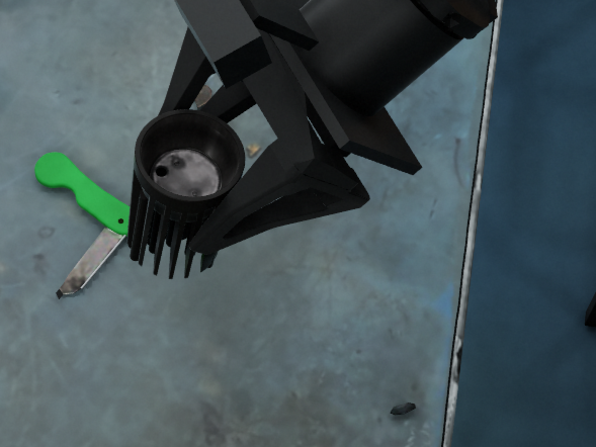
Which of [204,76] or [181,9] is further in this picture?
[204,76]

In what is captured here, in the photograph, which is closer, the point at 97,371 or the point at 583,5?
the point at 97,371

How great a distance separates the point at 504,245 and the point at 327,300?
3.331 ft

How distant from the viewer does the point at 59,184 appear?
3.901ft

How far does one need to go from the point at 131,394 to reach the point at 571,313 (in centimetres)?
105.3

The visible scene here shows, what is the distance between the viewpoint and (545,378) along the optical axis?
2099 millimetres

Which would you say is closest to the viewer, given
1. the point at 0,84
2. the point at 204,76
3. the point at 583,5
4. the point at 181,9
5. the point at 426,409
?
the point at 181,9

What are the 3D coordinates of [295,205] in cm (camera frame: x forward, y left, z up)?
(103.5, 0.1, 0.8)

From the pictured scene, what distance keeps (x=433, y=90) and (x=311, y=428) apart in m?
0.21

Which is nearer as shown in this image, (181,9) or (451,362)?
(181,9)

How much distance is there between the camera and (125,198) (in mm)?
1191

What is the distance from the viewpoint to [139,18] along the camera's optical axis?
1248 mm

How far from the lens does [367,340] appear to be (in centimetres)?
115.7

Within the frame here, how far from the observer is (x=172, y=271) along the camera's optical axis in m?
1.06

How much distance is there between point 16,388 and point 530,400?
1.02 m

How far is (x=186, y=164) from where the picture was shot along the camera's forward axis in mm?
1041

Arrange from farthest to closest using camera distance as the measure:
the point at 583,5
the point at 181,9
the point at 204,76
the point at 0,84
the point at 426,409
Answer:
the point at 583,5 > the point at 0,84 > the point at 426,409 > the point at 204,76 > the point at 181,9

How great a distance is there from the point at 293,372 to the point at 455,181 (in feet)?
0.47

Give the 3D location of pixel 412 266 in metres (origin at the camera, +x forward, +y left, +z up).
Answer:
(1.179, -0.059, -0.022)

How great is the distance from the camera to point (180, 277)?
1.17m

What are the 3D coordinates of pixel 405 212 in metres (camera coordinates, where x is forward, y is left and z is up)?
(1.195, -0.056, 0.006)

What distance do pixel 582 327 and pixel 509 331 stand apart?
2.70 inches

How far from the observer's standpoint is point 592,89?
88.90 inches
